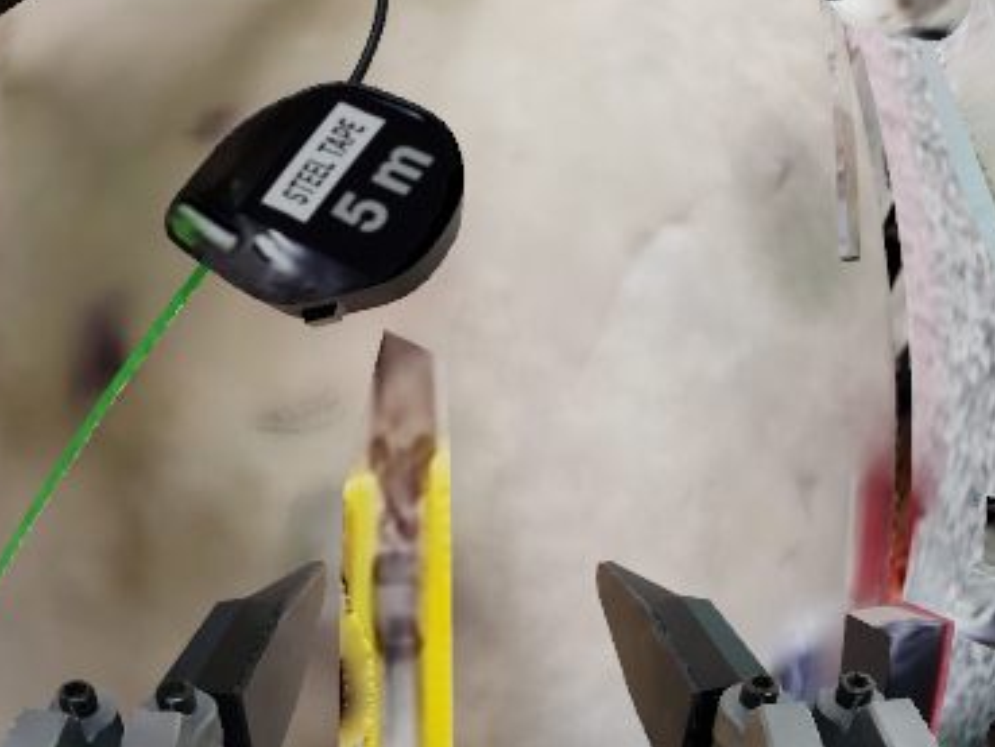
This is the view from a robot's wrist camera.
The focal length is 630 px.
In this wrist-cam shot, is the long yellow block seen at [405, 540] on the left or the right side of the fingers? left
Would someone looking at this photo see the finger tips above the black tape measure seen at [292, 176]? no
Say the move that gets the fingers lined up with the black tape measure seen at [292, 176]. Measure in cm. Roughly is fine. left by 5; up by 9
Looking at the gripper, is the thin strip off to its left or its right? right
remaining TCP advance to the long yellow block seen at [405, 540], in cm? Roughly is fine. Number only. 5
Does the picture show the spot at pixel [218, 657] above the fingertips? no
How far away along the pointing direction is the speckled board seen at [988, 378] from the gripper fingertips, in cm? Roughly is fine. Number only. 5
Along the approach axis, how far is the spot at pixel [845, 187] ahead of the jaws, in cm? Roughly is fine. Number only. 7
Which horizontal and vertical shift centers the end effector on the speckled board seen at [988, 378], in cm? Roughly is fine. right by 21; up by 3
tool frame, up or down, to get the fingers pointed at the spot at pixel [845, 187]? up
